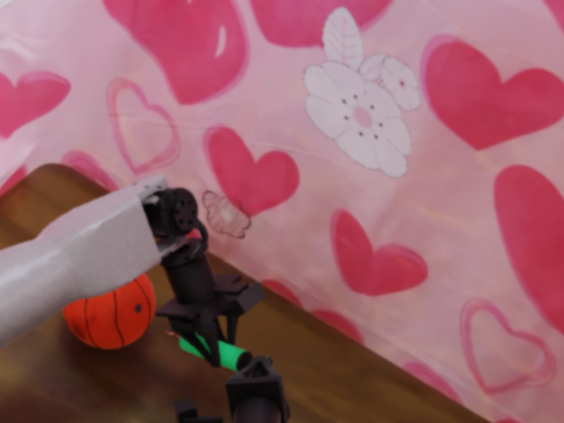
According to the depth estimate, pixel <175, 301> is 1.9m from the camera.
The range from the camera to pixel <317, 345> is 2.1m.
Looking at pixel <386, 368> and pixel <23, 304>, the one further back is pixel <386, 368>.
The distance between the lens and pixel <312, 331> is 2.2m.
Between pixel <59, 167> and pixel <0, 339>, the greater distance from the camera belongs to pixel <59, 167>.
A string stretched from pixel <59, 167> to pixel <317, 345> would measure 0.5m.
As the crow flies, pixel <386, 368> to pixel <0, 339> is 0.6m.
